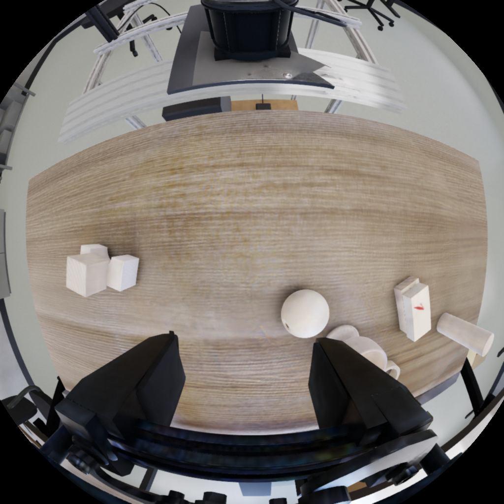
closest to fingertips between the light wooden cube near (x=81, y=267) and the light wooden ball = the light wooden ball
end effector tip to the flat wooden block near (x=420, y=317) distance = 20.2 cm
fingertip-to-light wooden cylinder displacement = right by 26.6 cm / down by 6.1 cm / forward by 8.1 cm
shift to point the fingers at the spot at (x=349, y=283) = right by 10.0 cm / up by 0.5 cm
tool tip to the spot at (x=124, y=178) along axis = 11.5 cm
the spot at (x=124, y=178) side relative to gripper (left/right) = left
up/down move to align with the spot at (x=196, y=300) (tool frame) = down by 1.1 cm
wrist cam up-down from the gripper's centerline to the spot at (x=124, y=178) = up by 11.5 cm
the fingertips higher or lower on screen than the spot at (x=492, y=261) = lower
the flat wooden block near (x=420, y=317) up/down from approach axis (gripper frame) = down by 3.1 cm
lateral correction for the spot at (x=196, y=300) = left
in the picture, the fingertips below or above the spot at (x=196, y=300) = below
